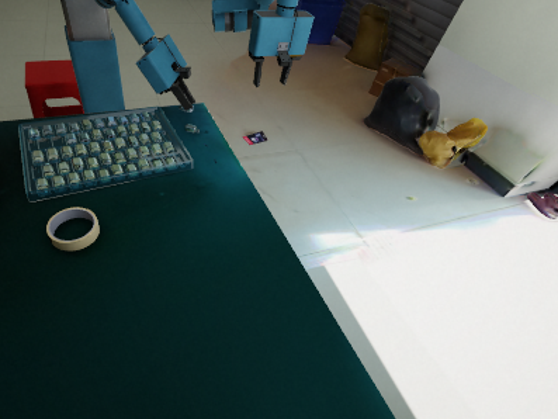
Q: Estimate depth: the masking tape roll at (78, 245).
[1] 29 centimetres
[2] 52 centimetres
A: [2]
Q: Find the depth of point (30, 69).
[1] 139 centimetres
[2] 267 centimetres
A: [1]
Q: what is distance of point (69, 14) to the camera
[1] 84 centimetres
[2] 145 centimetres
A: [1]
Q: Depth estimate for the blue-grey compartmented tray at (33, 176), please.
[1] 60 centimetres
[2] 42 centimetres
A: [1]
Q: Which is the closer of the two, point (75, 11) or point (111, 106)?
[1] point (75, 11)
[2] point (111, 106)
A: [1]
Q: How far is point (70, 45) from where the picture was taken?
[1] 88 centimetres
[2] 491 centimetres
[3] 156 centimetres
[4] 277 centimetres
A: [1]
Q: What is the distance between the camera and point (51, 93)?
[1] 138 centimetres
[2] 211 centimetres
A: [1]
